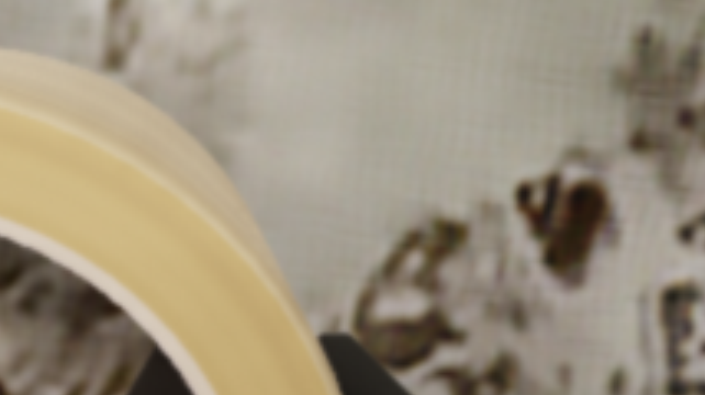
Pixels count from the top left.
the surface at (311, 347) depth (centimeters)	8.1
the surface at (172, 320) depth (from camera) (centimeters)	7.7
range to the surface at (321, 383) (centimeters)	8.2
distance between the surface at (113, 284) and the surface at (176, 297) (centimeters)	0.6
